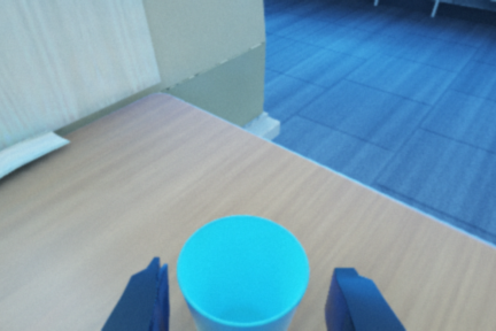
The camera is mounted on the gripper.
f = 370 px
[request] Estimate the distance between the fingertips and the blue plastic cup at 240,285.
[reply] The gap is 3.7cm.
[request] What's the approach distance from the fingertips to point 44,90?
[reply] Something like 16.3cm.
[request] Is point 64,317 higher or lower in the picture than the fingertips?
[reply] Point 64,317 is lower in the picture.
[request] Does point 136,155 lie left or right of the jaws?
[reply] That's left.
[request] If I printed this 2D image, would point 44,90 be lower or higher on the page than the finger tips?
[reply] In the 2D image, point 44,90 appears higher than the finger tips.
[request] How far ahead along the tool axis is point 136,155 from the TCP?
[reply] It's 13.5cm.
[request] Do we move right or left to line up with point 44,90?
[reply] Left.
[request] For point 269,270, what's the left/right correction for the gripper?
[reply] Around 0.9cm to the right.
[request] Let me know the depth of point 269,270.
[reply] It's roughly 14.7cm from the lens.
